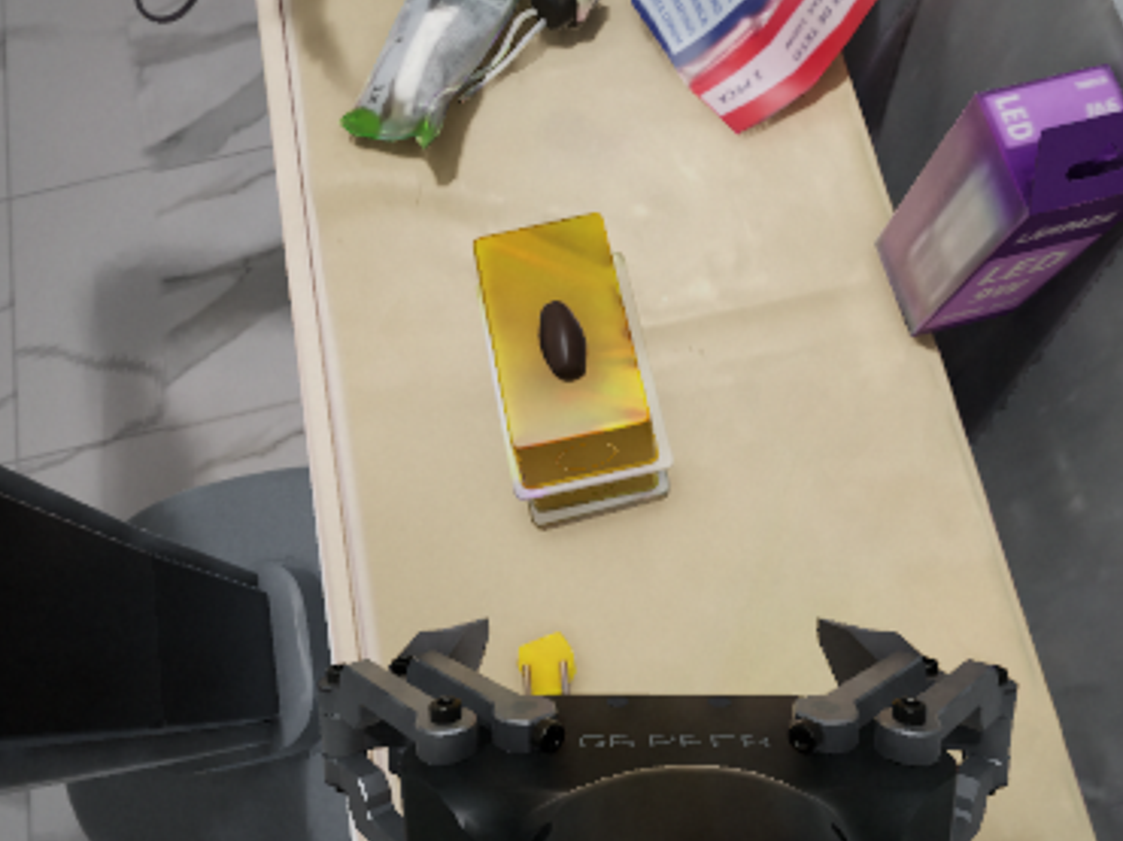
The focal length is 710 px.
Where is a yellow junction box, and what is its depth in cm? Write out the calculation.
Location: (593, 411)
Opposite edges: (540, 224), (595, 485)
Apparent span = √((595 - 540)² + (485 - 224)²) = 267 px
Actual span ≈ 10.9 cm
Distance = focal length × actual span / apparent span = 710 × 10.9 / 267 = 29.0 cm
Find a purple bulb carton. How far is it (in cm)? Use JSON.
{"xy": [954, 247], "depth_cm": 32.3}
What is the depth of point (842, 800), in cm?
10.6
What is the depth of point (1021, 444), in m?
0.40
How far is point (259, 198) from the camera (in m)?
1.40
